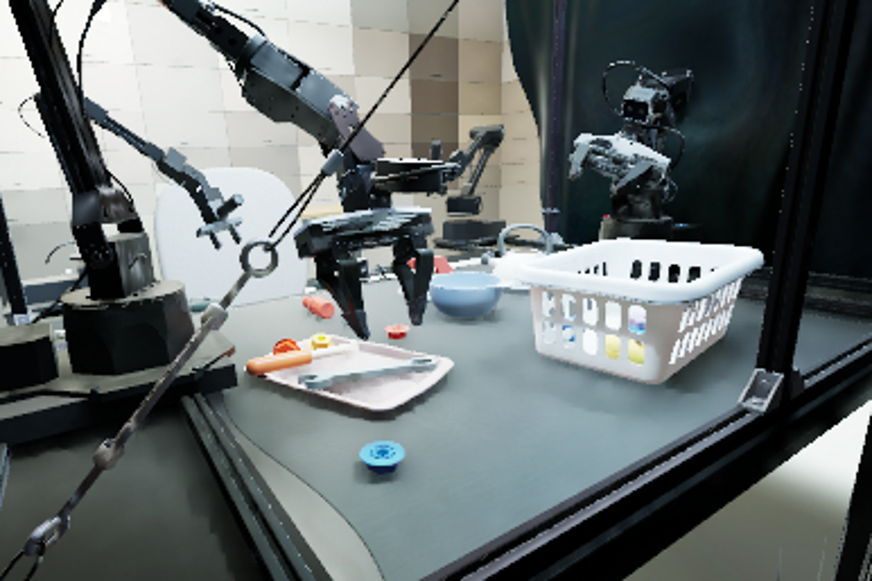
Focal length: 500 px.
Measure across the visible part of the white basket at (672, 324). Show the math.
Actual span ~ 25.3 cm
Edges: (530, 304), (729, 317)
Apparent span = sqrt((729 - 530)**2 + (317 - 304)**2) = 199 px
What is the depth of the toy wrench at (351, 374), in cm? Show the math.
Actual span ~ 16.0 cm
Edges: (298, 383), (437, 361)
Apparent span = sqrt((437 - 298)**2 + (383 - 361)**2) = 141 px
Distance = focal length * actual span / apparent span = 500 * 16.0 / 141 = 56.7 cm
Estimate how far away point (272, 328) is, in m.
0.791
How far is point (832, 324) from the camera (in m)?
0.680
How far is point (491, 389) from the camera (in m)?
0.537
